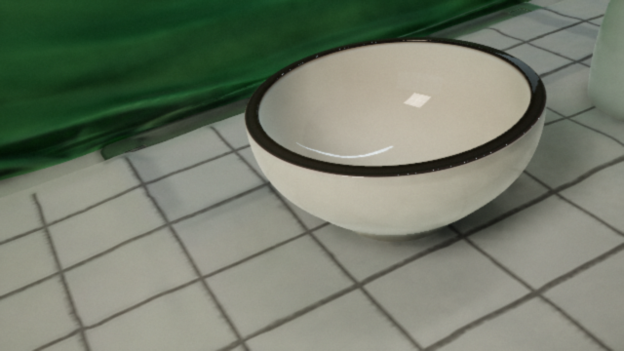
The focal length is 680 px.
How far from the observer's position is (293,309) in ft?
0.792

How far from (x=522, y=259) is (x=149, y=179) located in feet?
0.569

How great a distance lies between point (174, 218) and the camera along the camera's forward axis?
0.962 ft

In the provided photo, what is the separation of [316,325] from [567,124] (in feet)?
0.536

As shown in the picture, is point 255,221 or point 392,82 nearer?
point 255,221

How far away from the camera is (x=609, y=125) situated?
0.314m

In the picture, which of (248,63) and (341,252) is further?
(248,63)

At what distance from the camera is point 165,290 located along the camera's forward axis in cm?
25.8

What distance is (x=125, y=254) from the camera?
0.276 meters

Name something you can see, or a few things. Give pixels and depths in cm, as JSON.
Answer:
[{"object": "white bowl", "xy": [400, 100], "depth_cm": 30.6}]

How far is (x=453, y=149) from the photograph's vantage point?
0.943 feet

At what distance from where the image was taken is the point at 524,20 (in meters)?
0.427

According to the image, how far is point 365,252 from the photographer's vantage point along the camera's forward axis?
0.263m

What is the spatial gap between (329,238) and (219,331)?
6.0cm

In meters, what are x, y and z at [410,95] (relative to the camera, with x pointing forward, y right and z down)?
(0.305, 0.044, -0.036)

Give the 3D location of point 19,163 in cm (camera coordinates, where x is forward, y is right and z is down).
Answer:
(34.8, -15.0, -0.6)

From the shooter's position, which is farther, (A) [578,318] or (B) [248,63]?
(B) [248,63]

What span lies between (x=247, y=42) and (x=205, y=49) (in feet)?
0.083
